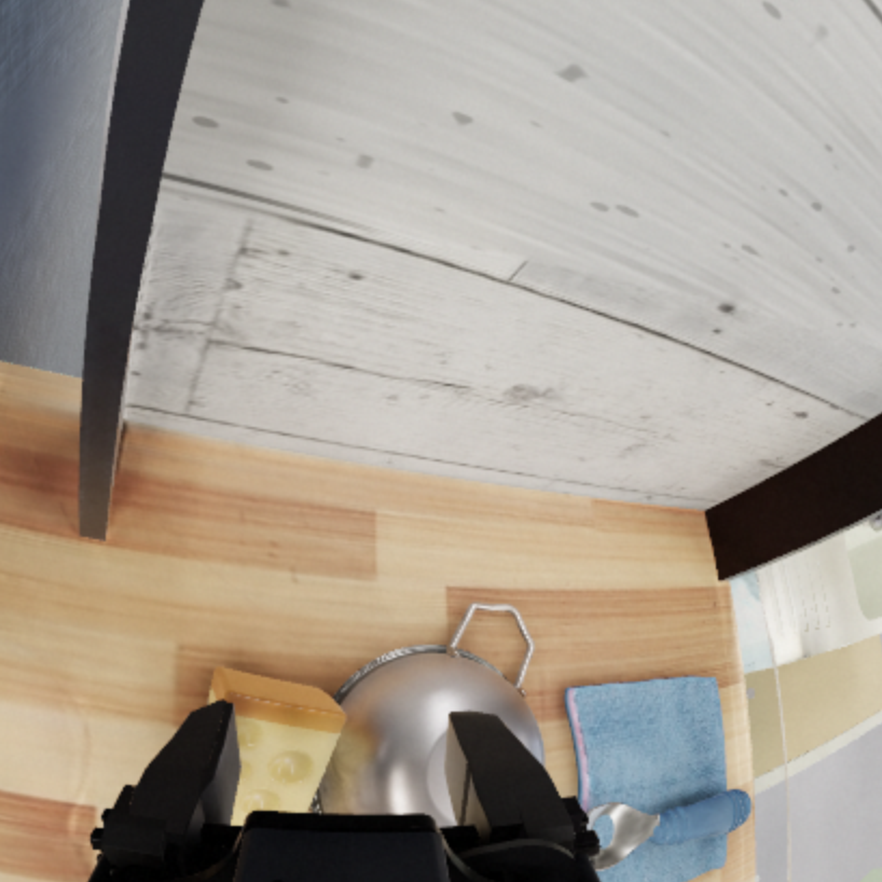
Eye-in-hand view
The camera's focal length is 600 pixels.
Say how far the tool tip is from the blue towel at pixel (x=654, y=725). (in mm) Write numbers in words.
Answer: One hundred seventy-six millimetres.
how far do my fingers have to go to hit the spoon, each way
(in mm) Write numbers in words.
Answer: Right: one hundred sixty millimetres; down: one hundred seven millimetres; forward: forty-nine millimetres.
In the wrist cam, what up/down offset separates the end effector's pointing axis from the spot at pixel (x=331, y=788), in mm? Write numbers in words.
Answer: Down: forty-three millimetres.
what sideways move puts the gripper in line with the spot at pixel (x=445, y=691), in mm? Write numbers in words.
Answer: Right: thirty-two millimetres.
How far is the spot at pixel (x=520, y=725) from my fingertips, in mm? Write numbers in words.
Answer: Eighty-one millimetres.
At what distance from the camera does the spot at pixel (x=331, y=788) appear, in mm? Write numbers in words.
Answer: One hundred sixty-four millimetres.
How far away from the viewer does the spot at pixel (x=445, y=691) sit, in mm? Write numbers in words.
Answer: One hundred eighty millimetres.
